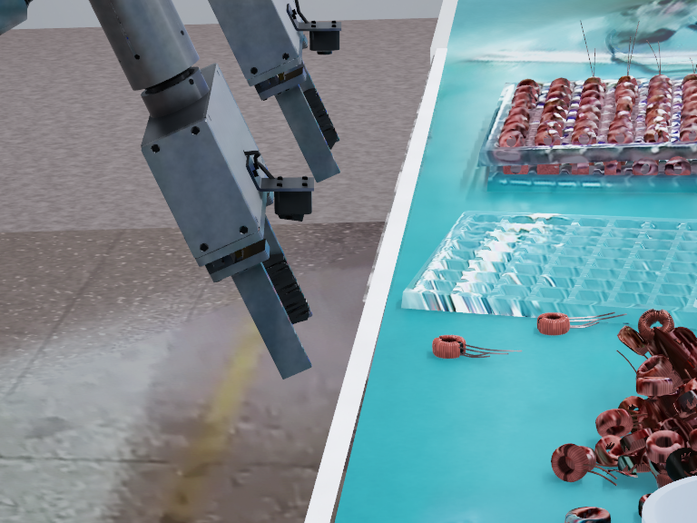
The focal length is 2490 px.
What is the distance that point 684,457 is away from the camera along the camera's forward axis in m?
1.709

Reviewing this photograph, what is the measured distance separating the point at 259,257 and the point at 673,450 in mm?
366

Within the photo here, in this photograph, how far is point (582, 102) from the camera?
8.733 feet

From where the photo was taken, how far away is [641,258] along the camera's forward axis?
7.365ft

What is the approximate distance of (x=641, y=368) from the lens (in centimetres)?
185.1

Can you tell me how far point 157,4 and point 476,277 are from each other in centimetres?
71.3

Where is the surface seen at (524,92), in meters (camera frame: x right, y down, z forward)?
(0.190, -0.183, 2.688)

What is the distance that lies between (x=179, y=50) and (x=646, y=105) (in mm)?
1211

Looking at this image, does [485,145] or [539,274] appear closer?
[539,274]

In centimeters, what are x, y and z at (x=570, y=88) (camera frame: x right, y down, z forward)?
(24.5, -19.1, 274.8)

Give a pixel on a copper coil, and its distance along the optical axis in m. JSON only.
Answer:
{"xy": [451, 349], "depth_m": 2.010}

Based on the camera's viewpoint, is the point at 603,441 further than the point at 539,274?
No

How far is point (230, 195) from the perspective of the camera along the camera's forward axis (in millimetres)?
1506

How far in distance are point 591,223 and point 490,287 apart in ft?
0.748

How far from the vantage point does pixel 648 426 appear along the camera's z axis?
1.813 m

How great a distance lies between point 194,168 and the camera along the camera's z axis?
4.925 ft

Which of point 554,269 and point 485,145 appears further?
point 485,145

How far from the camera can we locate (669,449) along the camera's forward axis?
5.635 feet
